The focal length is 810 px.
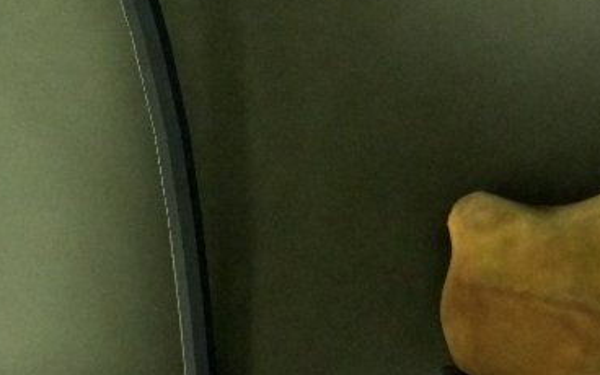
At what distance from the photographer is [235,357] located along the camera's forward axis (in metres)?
0.193

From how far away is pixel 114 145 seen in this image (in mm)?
188

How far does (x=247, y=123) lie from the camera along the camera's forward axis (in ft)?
0.599

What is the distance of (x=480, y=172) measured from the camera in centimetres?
17.6

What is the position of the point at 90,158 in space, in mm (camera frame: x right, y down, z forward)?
(-45, -6, 190)

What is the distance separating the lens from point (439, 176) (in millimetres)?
178

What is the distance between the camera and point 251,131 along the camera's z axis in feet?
0.600

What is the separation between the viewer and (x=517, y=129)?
17.4 cm

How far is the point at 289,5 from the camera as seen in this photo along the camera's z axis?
0.580ft

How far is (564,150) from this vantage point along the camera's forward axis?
0.566ft

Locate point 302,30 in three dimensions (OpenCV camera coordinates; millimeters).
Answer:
(1, -33, 177)
